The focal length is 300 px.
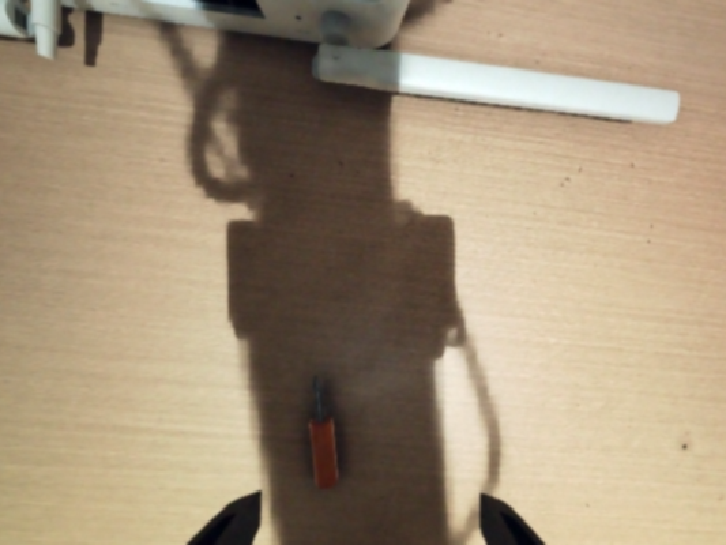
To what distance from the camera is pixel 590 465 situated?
165 millimetres

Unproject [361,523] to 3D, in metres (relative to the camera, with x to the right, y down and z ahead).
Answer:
(0.001, 0.140, 0.169)

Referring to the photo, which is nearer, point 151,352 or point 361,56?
point 361,56

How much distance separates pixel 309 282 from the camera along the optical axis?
0.160m

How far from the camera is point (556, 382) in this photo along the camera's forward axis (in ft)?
0.533

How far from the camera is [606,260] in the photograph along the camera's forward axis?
0.157 m

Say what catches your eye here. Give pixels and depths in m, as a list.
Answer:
- orange handle (324,448): 0.154 m

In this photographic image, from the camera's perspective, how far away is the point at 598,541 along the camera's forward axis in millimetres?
169

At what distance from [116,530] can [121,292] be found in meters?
0.128

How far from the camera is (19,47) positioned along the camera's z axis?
0.507 feet

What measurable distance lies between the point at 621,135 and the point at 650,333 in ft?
0.366

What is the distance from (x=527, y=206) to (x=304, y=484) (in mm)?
194

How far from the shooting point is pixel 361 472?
0.167 metres

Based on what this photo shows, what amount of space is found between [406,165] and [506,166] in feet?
0.175

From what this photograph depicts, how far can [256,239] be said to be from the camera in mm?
159

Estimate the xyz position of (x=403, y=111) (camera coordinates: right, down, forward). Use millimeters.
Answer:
(22, -83, 154)
